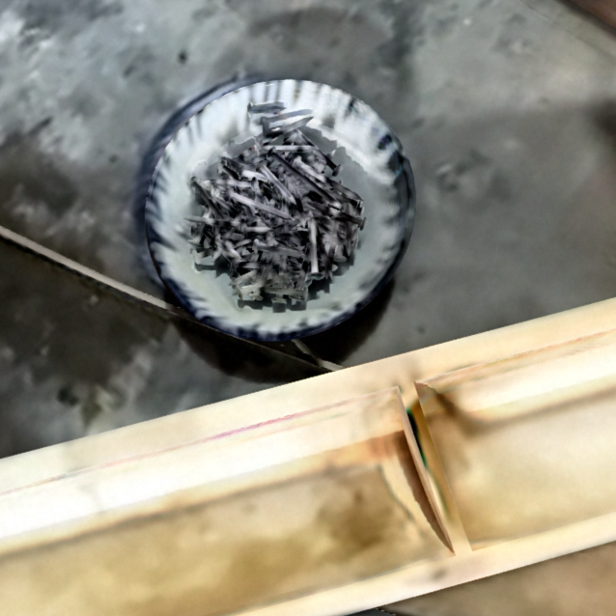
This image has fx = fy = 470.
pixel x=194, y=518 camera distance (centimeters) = 13.3
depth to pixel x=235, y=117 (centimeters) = 16.8
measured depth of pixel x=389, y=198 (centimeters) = 15.7
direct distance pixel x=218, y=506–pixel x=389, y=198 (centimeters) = 10.9
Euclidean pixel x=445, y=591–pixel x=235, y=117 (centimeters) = 17.0
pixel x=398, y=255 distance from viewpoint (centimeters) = 14.2
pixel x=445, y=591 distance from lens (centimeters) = 14.0
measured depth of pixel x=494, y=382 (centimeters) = 12.9
